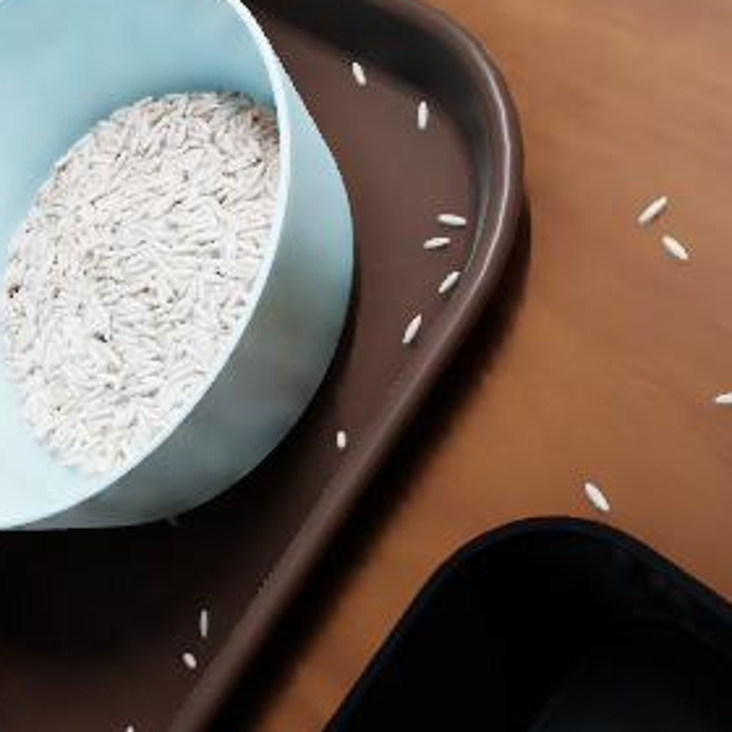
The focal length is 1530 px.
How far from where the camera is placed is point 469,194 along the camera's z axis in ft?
0.991

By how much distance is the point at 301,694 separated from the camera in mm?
291

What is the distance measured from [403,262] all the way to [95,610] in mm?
96

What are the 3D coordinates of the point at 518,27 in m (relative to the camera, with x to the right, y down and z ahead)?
(0.030, -0.068, 0.313)

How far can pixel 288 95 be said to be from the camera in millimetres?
273

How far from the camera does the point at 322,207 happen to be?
0.282 meters

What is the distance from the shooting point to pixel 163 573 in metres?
0.311

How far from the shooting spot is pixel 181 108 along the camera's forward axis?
1.083ft

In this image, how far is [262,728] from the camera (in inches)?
11.55

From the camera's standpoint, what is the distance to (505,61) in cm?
31.2

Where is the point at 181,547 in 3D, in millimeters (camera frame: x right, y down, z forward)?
(-38, 37, 310)

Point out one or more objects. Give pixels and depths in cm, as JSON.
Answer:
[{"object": "rice", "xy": [194, 275], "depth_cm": 31.1}, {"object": "light blue bowl", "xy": [50, 66], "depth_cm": 33.1}]
